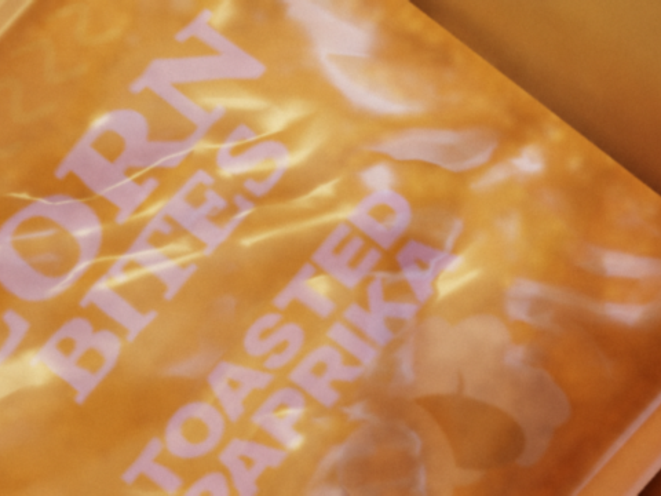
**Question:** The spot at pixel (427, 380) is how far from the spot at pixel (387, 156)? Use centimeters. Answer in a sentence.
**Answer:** The distance is about 3.9 cm.

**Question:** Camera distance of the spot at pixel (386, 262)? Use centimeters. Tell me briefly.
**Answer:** Close to 34.0 cm.

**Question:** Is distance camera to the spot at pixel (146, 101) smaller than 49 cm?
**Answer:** Yes.

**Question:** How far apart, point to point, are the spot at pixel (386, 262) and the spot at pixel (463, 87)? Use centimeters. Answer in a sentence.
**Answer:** It comes to 3.6 cm.

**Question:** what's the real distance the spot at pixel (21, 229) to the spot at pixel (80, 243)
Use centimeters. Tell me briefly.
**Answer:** ~1.0 cm

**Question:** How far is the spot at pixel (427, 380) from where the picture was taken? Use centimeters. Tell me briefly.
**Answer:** 33.8 cm from the camera.

